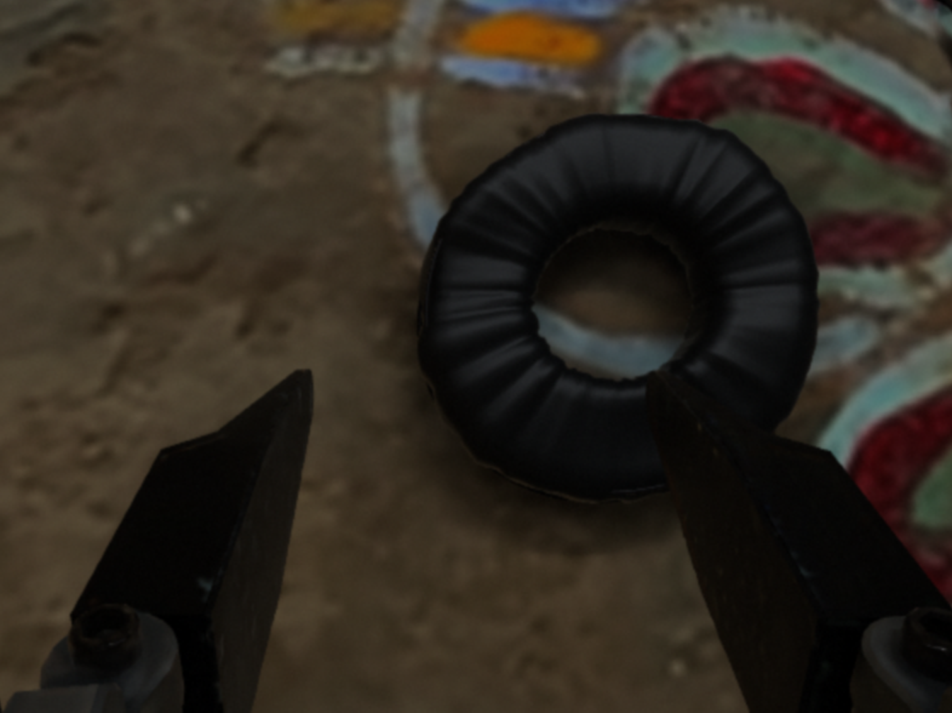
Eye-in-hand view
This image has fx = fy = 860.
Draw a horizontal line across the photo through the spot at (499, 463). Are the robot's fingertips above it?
Yes.
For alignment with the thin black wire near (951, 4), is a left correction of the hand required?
no
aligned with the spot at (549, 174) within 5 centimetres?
yes
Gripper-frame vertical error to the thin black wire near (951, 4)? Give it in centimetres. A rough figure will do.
Should be 5 centimetres up.
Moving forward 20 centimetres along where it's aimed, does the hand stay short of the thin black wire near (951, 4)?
no
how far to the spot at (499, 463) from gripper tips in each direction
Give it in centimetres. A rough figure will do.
1 centimetre to the right, 3 centimetres down and 3 centimetres forward in the hand's frame.
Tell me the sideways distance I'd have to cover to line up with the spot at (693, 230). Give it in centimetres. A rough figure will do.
About 5 centimetres to the right, I think.
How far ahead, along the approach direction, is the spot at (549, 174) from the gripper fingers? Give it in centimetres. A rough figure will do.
Something like 6 centimetres.
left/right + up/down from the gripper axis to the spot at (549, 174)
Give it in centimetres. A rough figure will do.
In gripper coordinates, pointing the fingers straight at the spot at (549, 174) calls for a shift of 2 centimetres to the right and 2 centimetres up.
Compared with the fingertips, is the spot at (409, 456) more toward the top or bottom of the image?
The spot at (409, 456) is nearer the bottom of the image than the fingertips.
